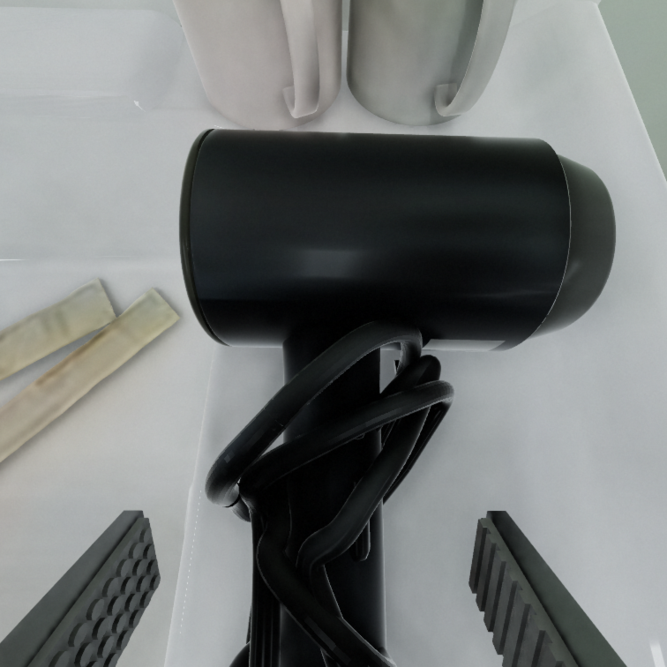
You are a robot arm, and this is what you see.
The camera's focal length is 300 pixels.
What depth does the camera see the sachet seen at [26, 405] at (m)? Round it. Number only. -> 0.25
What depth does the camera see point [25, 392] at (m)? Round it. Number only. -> 0.25
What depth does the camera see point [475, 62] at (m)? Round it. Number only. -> 0.12
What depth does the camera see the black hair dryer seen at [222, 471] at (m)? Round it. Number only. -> 0.06
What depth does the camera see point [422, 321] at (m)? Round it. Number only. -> 0.09
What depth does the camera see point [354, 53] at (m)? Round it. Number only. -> 0.17
